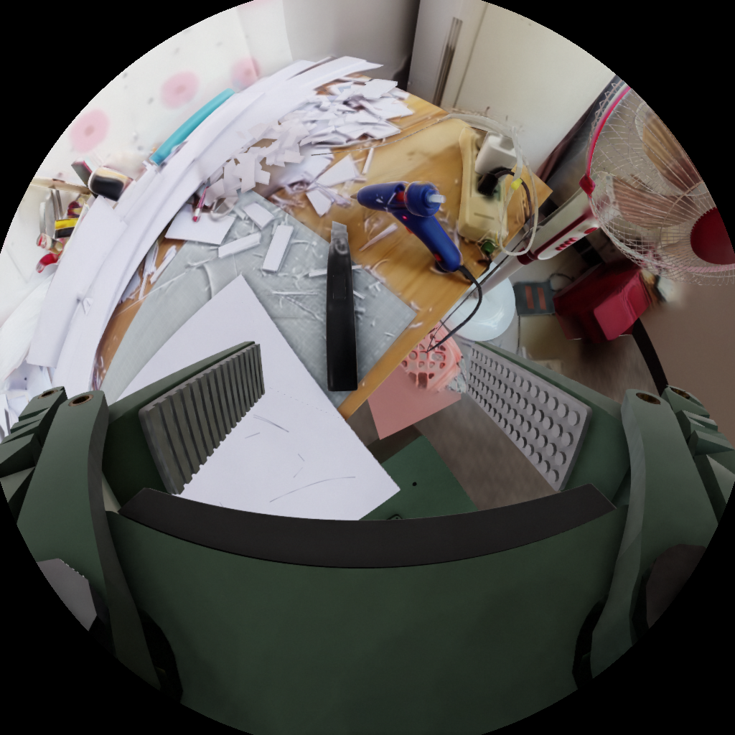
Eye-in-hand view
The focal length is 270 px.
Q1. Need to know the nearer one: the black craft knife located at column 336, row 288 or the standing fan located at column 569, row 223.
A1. black craft knife

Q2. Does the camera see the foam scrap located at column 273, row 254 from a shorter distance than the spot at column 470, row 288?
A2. Yep

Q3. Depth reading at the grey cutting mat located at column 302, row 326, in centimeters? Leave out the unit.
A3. 26.6

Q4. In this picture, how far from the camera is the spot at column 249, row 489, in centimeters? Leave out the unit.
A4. 25.4

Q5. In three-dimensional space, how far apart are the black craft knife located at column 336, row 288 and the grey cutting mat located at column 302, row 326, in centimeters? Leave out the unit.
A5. 5.4

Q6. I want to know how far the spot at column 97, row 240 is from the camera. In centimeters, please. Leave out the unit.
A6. 21.6

